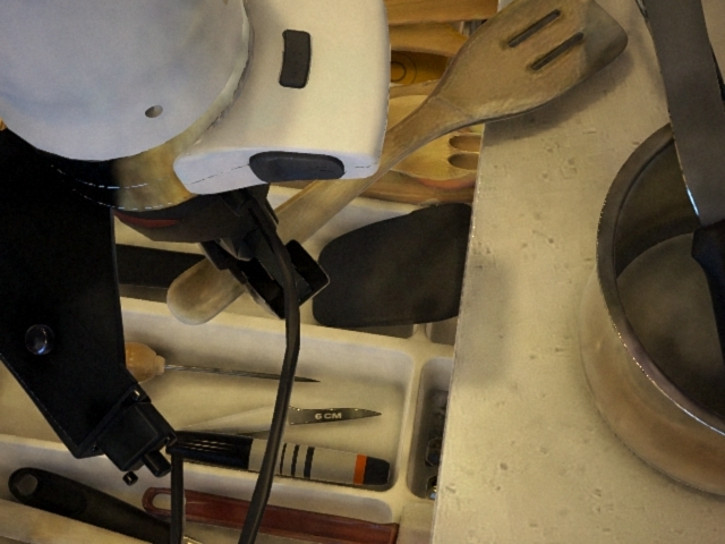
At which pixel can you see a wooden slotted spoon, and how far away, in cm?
(503, 82), 63.9 cm

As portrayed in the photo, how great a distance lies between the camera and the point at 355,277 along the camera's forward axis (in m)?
0.770

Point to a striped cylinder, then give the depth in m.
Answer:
(309, 456), 0.724 m

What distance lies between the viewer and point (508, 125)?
0.665 m

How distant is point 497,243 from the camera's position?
633mm

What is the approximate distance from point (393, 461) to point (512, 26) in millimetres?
275

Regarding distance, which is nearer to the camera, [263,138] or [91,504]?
[263,138]

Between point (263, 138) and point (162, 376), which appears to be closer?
point (263, 138)

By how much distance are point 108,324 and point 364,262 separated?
0.382 meters

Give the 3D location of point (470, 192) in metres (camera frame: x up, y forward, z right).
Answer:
(0.051, 0.761, 0.070)

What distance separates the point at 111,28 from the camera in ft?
1.014

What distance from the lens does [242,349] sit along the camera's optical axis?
29.77 inches

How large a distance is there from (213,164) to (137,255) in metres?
0.404

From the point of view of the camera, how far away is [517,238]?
2.082 feet

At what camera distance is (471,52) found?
2.120ft

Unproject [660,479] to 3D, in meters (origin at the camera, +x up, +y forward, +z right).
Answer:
(-0.102, 0.579, 0.146)

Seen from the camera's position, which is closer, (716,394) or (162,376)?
(716,394)

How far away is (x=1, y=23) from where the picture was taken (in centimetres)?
29.5

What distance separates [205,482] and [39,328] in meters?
0.326
